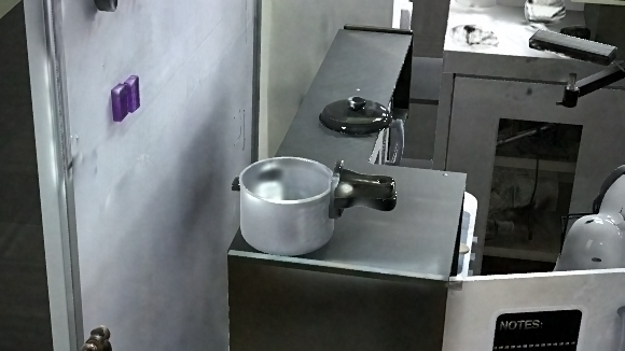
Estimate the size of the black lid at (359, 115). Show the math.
Physical size ≈ 11.7 cm
Edges: (318, 115), (391, 115)
Size in the image = 391 - 318 = 73 px
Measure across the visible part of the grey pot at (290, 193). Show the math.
Physical size ≈ 19.8 cm
Edges: (240, 206), (394, 206)
Size in the image = 394 - 240 = 154 px
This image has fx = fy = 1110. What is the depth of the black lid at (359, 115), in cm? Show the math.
Distance = focal length * physical size / size in the image = 1110 * 11.7 / 73 = 177.9 cm
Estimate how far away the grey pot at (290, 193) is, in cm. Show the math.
Distance = focal length * physical size / size in the image = 1110 * 19.8 / 154 = 142.7 cm
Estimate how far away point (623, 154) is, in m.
2.613
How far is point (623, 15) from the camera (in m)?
2.477
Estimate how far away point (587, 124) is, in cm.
259.3
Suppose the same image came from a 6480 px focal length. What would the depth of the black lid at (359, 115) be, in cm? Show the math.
Distance = focal length * physical size / size in the image = 6480 * 11.7 / 73 = 1038.6 cm
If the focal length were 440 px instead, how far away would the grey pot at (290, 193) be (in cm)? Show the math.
Distance = focal length * physical size / size in the image = 440 * 19.8 / 154 = 56.6 cm
